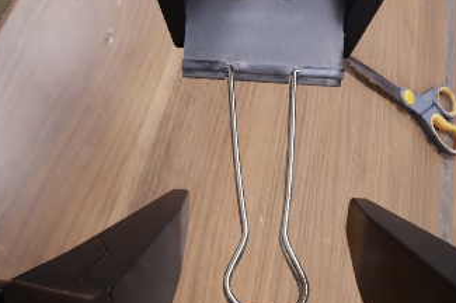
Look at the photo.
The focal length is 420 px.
Q1. How far from the camera would you say the binder clip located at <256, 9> is?
A1. about 13.4cm

Q2. How far apart are the fingertips and pixel <338, 188>?
A2. about 29.7cm

Q3. In the wrist-mounted camera's frame, is an up or a down shift needed to point at the binder clip?
A3. up

Q4. Along the approach direction, how far must the gripper still advance to reach the scissors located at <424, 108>?
A4. about 36.3cm

Q5. lateral offset of the scissors from the gripper fingers?
A5. 19.6cm right

Q6. Tell me the sideways distance I'd have to cover to line up with the binder clip.
A6. 0.3cm left

